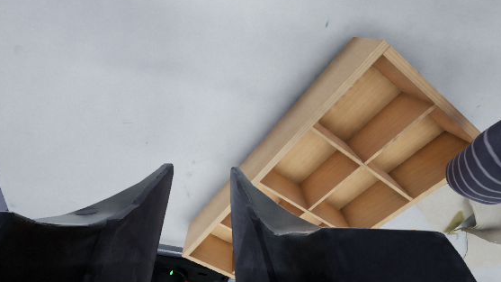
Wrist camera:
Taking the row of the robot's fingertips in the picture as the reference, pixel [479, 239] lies below it.
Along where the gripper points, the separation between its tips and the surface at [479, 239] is 1.9 centimetres.
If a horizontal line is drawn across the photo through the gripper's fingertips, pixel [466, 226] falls below it.
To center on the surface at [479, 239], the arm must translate right.
